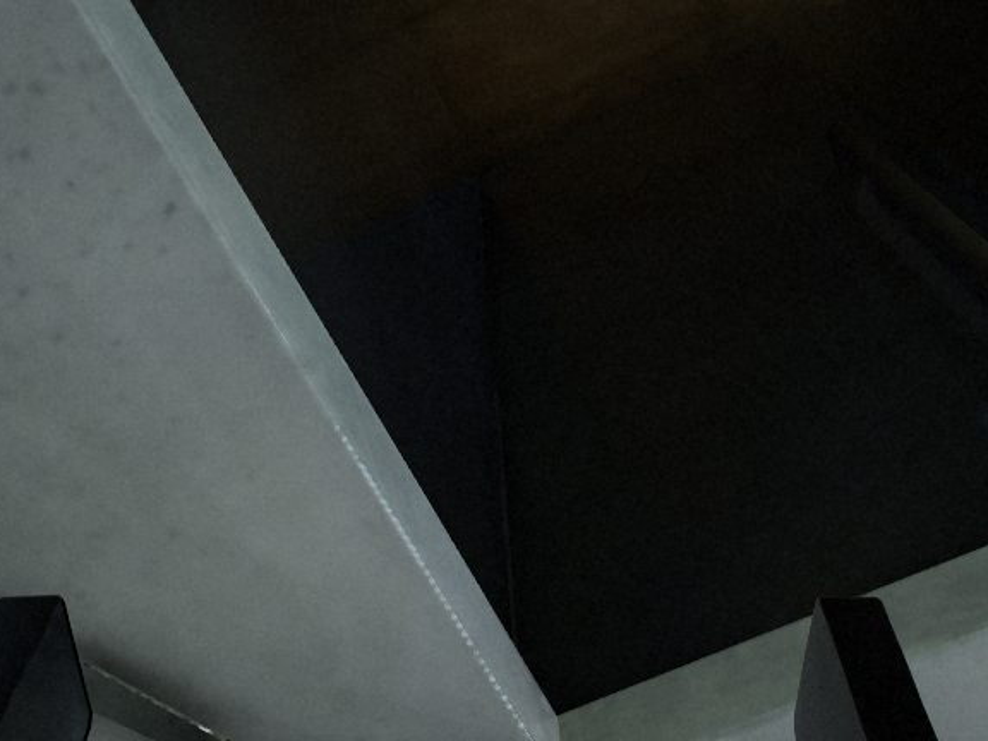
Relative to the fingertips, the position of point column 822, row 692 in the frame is lower.
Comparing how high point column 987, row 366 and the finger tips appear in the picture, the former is higher.
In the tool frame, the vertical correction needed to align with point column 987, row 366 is 15.6 cm down.
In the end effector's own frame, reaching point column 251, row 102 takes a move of 9.2 cm to the left, 4.7 cm down and 33.4 cm forward.
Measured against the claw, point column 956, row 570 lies right.
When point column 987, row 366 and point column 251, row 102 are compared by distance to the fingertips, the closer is point column 251, row 102.
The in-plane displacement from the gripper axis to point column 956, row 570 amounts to 15.7 cm to the right and 15.9 cm down.
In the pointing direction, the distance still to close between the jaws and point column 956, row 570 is 18.9 cm.
